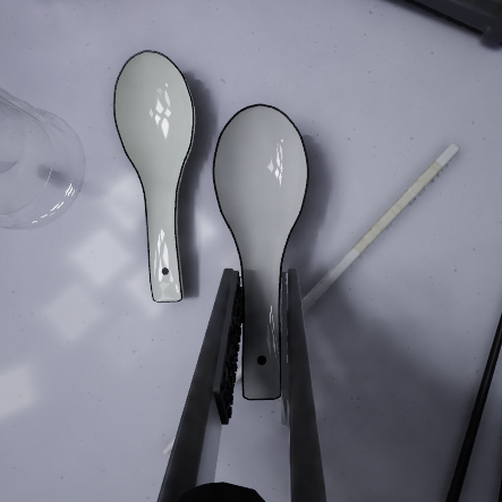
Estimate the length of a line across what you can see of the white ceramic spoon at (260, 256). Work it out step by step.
Actual span ≈ 13.0 cm
Edges: (260, 103), (260, 399)
Span in the image = 399 − 103 = 296 px
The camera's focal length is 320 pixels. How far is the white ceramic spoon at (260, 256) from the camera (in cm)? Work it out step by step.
Distance from the camera = focal length × actual span ÷ span in the image = 320 × 13.0 ÷ 296 = 14.1 cm
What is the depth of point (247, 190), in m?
0.154
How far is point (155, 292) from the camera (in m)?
0.165
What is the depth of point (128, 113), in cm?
17.0
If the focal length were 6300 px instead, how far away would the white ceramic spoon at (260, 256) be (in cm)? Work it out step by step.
Distance from the camera = focal length × actual span ÷ span in the image = 6300 × 13.0 ÷ 296 = 276.7 cm
